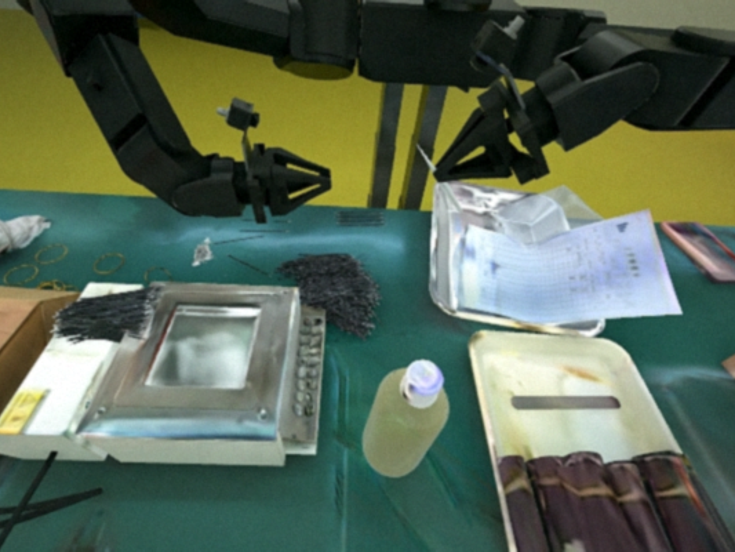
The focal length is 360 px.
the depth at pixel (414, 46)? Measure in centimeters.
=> 59.2 cm
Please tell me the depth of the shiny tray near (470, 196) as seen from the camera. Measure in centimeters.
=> 74.6 cm
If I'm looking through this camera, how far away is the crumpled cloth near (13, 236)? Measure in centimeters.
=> 57.2 cm
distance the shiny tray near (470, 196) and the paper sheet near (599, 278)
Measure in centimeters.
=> 28.6 cm
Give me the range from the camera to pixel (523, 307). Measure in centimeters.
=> 58.3 cm
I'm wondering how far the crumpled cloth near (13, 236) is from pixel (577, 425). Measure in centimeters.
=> 90.5 cm
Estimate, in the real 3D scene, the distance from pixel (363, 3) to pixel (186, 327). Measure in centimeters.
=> 54.0 cm
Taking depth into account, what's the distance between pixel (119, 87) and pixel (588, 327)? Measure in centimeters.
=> 67.3 cm
